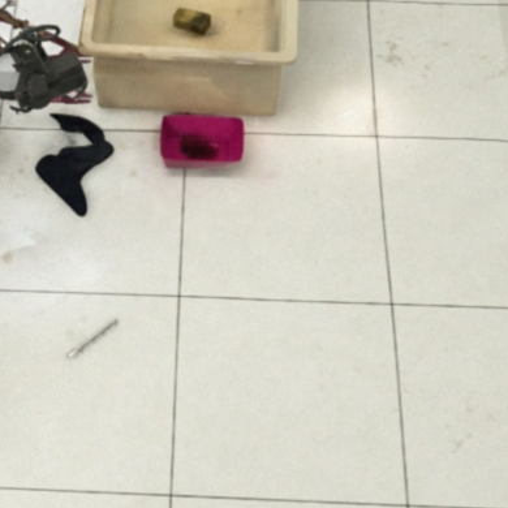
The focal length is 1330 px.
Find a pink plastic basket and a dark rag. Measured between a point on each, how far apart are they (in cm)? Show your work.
Pink plastic basket: at (219, 136), depth ~ 278.7 cm
Dark rag: at (69, 169), depth ~ 273.3 cm
Difference across the image ~ 32.0 cm
Depth difference = 278.7 - 273.3 = 5.4 cm
Total distance = sqrt(difference across the image**2 + depth difference**2) = sqrt(32.0**2 + 5.4**2) = 32.5 cm
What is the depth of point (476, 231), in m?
2.623
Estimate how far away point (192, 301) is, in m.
2.545
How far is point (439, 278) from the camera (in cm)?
255.7
